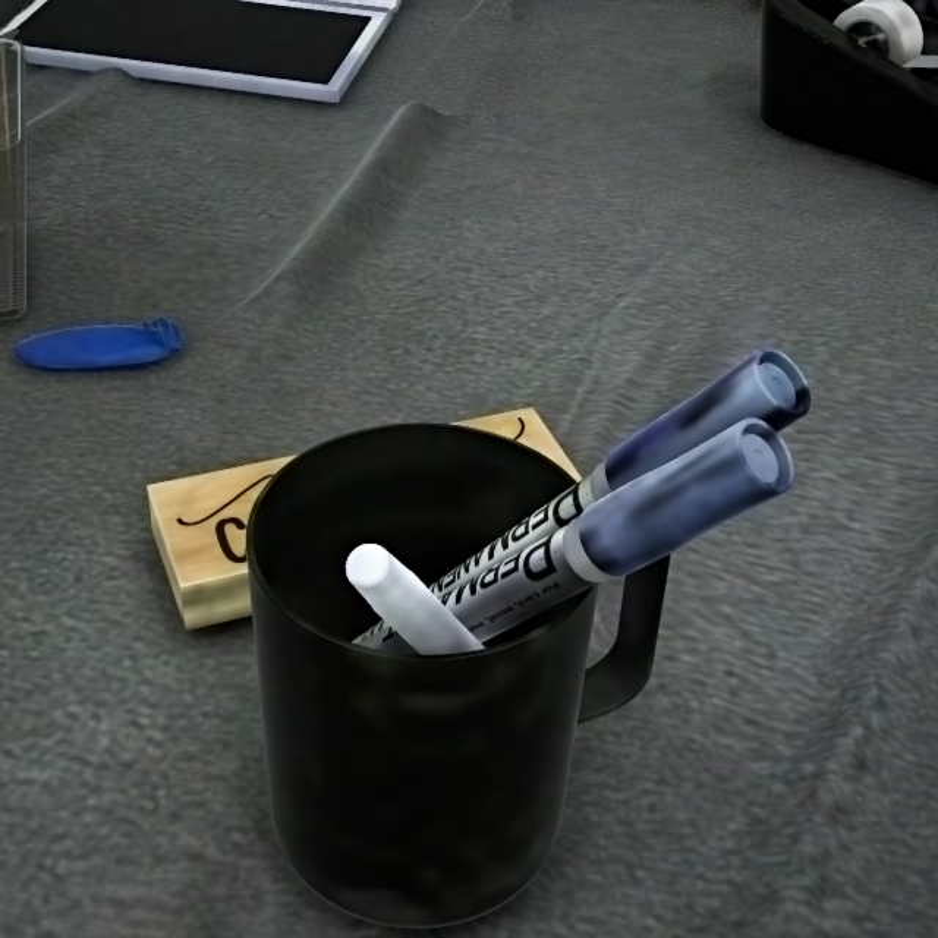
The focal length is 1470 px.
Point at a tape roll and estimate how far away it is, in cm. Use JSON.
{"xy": [902, 30], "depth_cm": 69.2}
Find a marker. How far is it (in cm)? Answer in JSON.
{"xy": [579, 553], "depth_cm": 30.7}
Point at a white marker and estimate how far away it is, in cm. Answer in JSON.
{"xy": [392, 578], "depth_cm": 26.9}
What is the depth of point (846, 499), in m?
0.521
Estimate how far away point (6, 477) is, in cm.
50.9
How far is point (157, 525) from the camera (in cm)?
46.2
